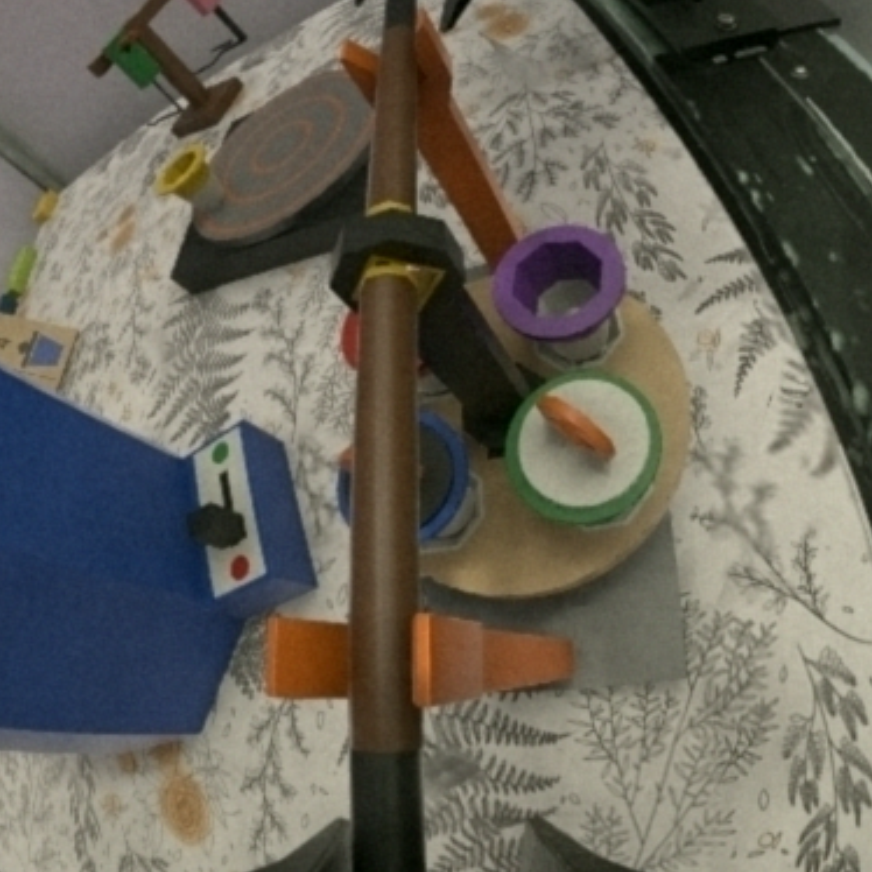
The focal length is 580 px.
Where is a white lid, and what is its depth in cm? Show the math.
Location: (563, 451)
Opposite edges: (518, 444), (649, 444)
Apparent size = 649 - 518 = 131 px
Actual size ~ 3.7 cm
Depth = focal length * actual size / apparent size = 580 * 3.7 / 131 = 16.4 cm
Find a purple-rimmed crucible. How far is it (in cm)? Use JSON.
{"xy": [560, 306], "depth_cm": 21.2}
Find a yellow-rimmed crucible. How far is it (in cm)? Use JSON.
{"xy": [185, 178], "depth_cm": 33.9}
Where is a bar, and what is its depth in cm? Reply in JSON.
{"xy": [385, 761], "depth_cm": 8.2}
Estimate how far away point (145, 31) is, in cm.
43.8
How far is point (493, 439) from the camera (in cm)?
20.1
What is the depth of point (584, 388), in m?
0.161
